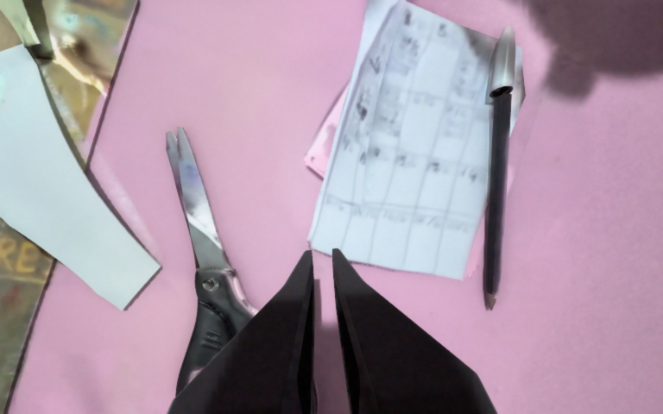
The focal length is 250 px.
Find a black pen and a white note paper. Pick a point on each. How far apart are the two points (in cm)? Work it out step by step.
Black pen: at (494, 284), depth ≈ 16.6 cm
White note paper: at (421, 78), depth ≈ 16.2 cm
Offset across the image ≈ 14.1 cm
Depth offset = 16.6 - 16.2 = 0.4 cm
Total distance = √(offset across the image² + depth offset²) = √(14.1² + 0.4²) = 14.1 cm
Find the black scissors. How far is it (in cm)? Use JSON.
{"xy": [220, 283], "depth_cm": 15.5}
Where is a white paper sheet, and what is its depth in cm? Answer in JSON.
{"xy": [94, 247], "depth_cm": 15.2}
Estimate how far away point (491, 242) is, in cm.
16.5
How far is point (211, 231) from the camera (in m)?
0.157
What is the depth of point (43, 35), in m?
0.145
